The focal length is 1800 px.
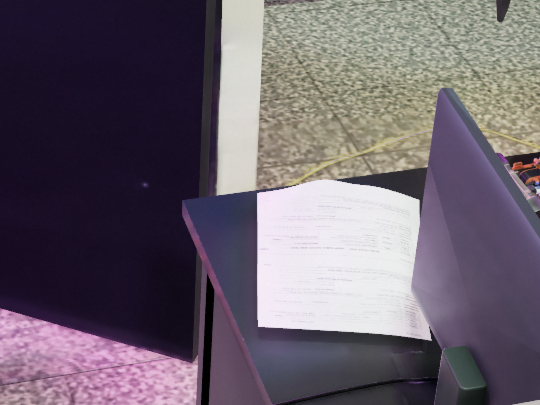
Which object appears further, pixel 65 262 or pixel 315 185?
pixel 65 262

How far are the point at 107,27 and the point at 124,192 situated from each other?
1.088 ft

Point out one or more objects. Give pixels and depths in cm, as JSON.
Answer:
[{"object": "white paper sheet", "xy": [312, 269], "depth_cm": 229.2}]

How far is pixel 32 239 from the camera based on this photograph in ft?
11.003

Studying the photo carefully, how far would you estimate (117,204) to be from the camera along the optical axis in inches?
127.22

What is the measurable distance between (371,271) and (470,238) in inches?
14.72

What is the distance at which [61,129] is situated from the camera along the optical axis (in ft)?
10.448

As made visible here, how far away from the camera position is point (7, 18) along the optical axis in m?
3.095

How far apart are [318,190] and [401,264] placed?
0.169 meters

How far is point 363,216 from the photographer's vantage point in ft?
7.812

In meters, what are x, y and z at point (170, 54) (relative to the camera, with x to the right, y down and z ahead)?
(-0.166, -0.248, 3.010)

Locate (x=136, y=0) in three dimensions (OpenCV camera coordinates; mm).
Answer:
(-221, -334, 2976)

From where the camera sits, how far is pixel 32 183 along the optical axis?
3.278 meters

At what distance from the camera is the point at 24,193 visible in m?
3.299

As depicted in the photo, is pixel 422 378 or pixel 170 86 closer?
pixel 422 378

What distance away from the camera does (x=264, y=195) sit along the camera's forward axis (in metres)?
2.425

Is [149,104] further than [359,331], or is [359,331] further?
[149,104]

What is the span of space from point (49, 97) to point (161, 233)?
1.036 ft
